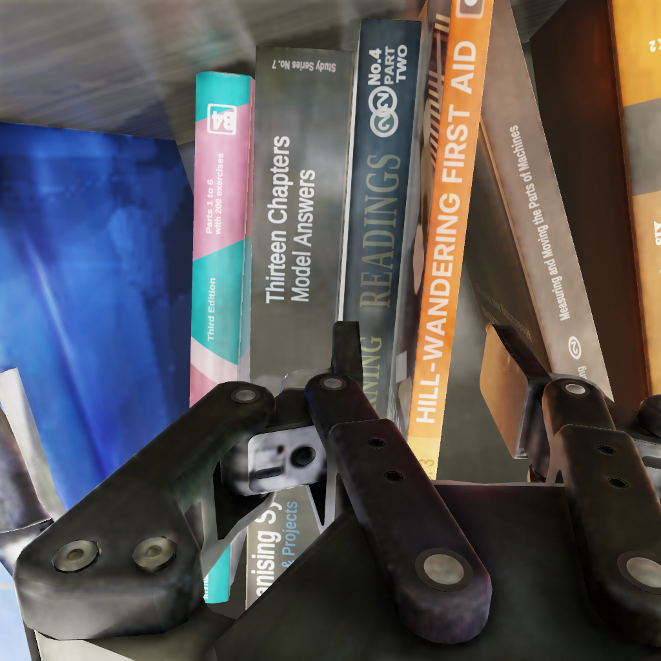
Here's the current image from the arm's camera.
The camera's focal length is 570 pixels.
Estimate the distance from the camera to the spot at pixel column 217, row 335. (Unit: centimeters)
From the lens, the spot at pixel column 217, row 335 is about 23.4cm away.
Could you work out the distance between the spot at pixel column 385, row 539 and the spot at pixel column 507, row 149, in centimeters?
The actual distance between the spot at pixel column 385, row 539 and the spot at pixel column 507, row 149 is close to 19.3cm.
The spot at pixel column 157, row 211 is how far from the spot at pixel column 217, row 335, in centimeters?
The actual distance between the spot at pixel column 217, row 335 and the spot at pixel column 157, row 211 is close to 10.9cm.
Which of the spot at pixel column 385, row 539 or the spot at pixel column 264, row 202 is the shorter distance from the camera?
Out of the spot at pixel column 385, row 539 and the spot at pixel column 264, row 202, closest to the camera is the spot at pixel column 385, row 539.
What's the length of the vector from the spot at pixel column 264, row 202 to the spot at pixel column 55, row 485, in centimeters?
Straight-line distance, the spot at pixel column 264, row 202 to the spot at pixel column 55, row 485: 11.6cm.
